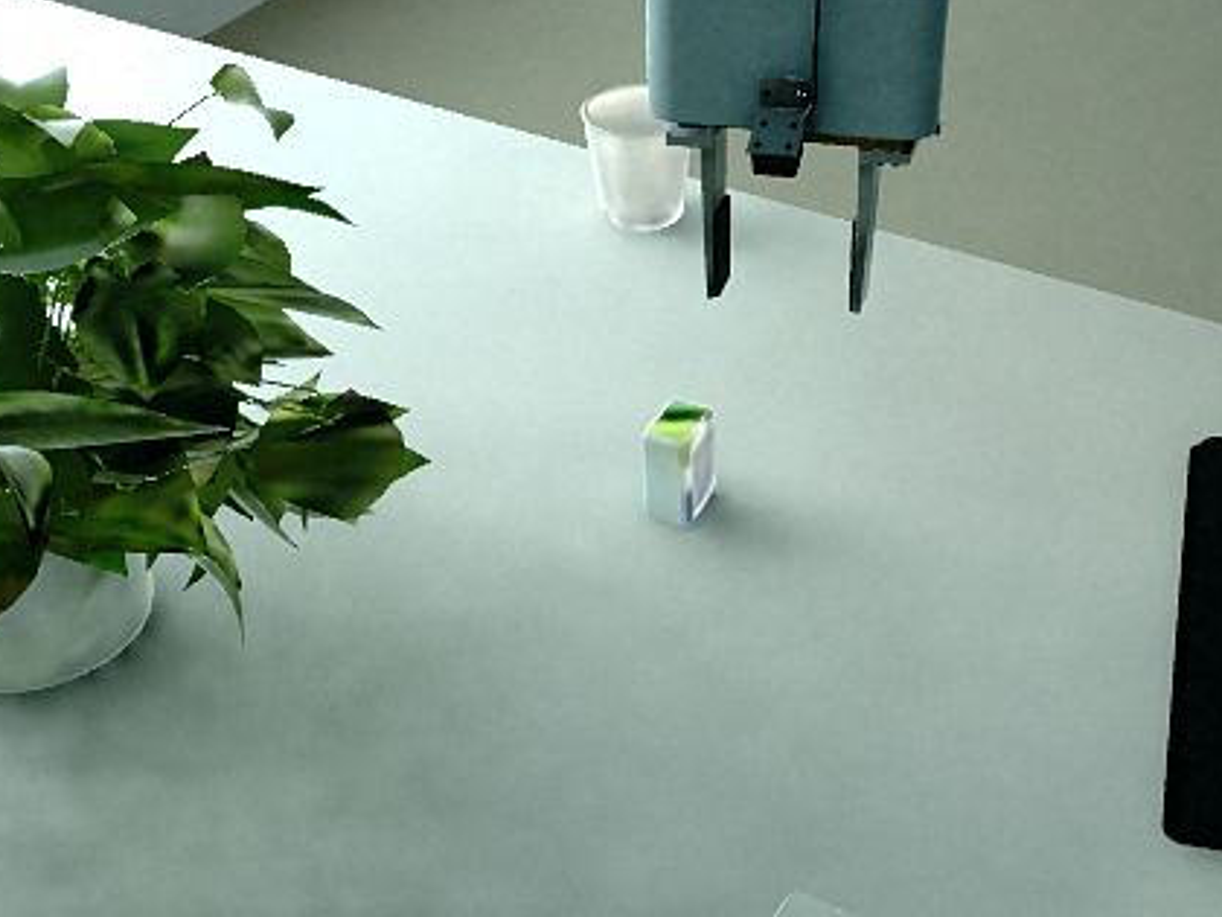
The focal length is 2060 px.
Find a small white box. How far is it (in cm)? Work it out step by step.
Location: (673, 438)
Edges: (679, 398), (679, 524)
Size in pixels = 524 - 398 = 126 px
Physical size ≈ 7.3 cm
Depth = focal length · physical size / size in pixels = 2060 · 7.3 / 126 = 119.3 cm
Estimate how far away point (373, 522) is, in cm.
122.0
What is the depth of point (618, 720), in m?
1.075
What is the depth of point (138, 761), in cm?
106.0
